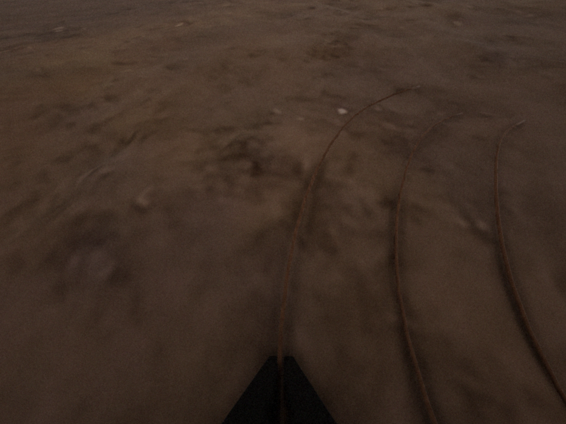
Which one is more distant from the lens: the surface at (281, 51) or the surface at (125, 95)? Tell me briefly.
Looks like the surface at (281, 51).
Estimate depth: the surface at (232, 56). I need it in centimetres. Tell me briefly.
33.4 centimetres, roughly.
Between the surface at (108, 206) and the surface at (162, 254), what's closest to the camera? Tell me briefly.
The nearer one is the surface at (162, 254).
